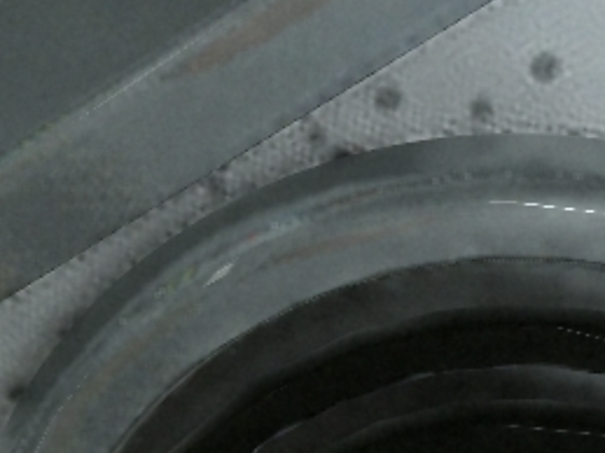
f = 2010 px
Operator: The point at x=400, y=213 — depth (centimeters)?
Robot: 22.7 cm
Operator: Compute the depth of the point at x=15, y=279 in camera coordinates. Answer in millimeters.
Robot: 240 mm
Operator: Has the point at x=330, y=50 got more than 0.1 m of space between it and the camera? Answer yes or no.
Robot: yes
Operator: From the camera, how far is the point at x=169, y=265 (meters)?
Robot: 0.234 m
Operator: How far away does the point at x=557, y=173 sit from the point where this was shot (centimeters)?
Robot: 22.8 cm
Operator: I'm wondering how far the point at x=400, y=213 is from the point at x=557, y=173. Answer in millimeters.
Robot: 18 mm
